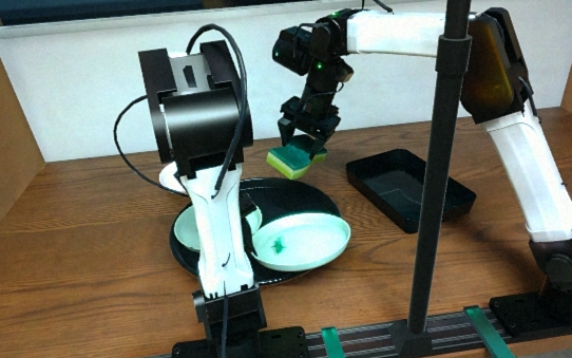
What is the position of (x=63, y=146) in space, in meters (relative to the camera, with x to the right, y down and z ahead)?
(-0.643, -0.095, 1.224)

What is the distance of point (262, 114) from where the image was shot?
124.9 centimetres

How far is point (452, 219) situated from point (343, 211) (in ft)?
0.756

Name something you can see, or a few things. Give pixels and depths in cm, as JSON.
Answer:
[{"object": "pale green plate", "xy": [329, 238], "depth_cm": 77.6}, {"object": "green sponge", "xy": [299, 146], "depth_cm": 83.4}]

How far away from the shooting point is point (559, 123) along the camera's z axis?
49.49 inches

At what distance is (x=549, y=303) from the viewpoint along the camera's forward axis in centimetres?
63.0

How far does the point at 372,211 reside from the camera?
3.077ft

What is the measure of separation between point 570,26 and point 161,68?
4.262ft

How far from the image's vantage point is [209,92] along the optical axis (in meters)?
0.405

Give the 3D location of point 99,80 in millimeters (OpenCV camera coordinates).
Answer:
(-503, -265, 1141)

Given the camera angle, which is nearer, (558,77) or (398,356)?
(398,356)

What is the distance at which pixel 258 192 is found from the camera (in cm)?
102.7

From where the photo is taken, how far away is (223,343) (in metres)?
0.540

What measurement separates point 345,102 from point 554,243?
77.7 cm

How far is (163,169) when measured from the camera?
1161 millimetres

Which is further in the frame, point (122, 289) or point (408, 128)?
point (408, 128)

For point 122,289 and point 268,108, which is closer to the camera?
point 122,289

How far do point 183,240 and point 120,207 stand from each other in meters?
0.233
